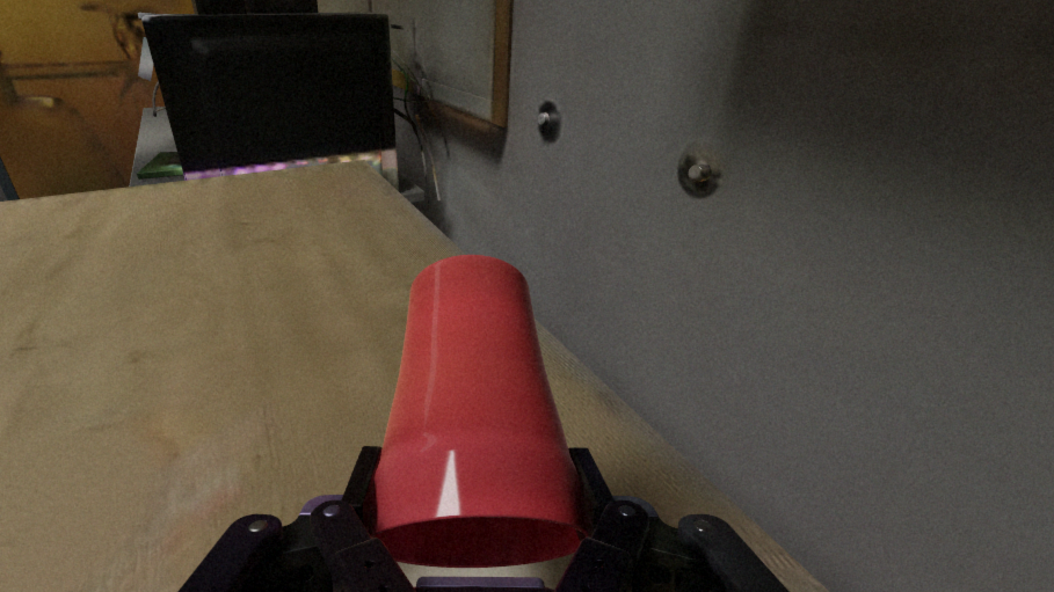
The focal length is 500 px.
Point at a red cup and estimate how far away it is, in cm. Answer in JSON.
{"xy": [509, 454], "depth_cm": 15.1}
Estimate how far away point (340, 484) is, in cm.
33.3
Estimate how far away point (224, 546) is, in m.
0.128
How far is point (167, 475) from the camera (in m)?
0.338
